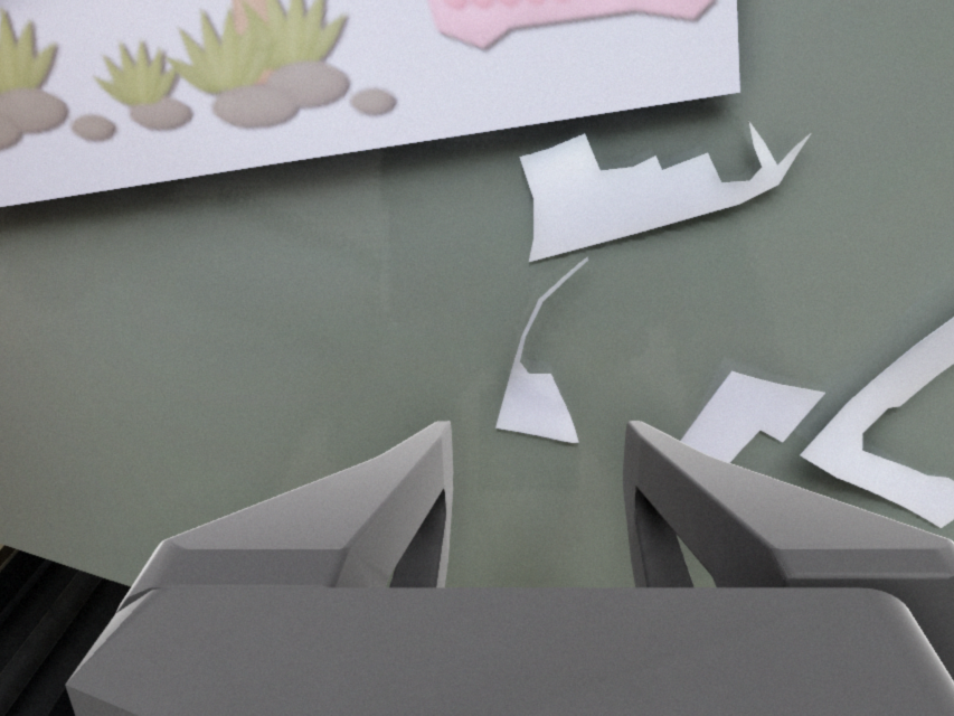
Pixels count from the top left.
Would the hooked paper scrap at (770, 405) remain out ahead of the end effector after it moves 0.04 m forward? Nope
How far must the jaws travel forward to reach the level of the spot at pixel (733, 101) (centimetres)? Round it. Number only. 2
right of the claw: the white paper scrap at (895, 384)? Yep
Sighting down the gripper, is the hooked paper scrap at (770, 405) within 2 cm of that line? Nope
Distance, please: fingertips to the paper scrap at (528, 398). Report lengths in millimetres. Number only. 21
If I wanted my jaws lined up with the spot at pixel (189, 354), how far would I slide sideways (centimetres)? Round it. 7 to the left
